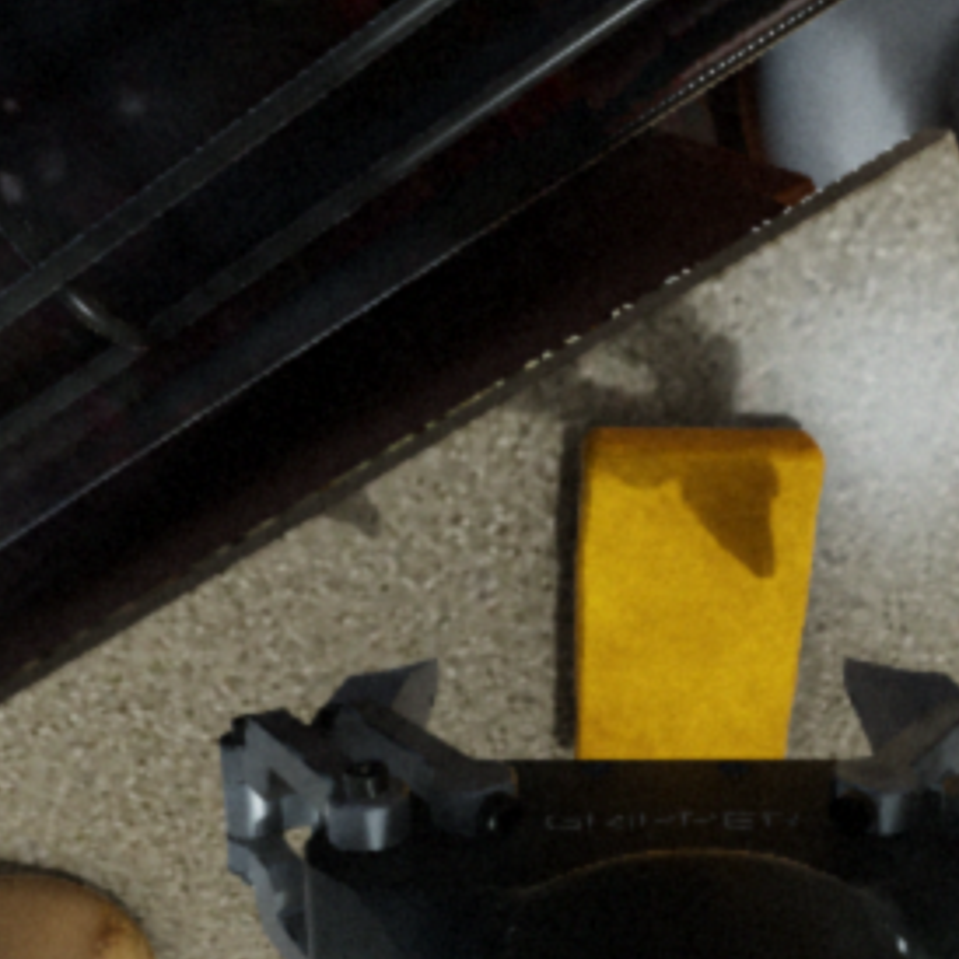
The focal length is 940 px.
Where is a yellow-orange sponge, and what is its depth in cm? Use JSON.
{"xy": [666, 642], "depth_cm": 26.2}
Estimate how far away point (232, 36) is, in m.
0.247
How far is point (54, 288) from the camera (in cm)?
22.7
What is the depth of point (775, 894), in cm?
8.4
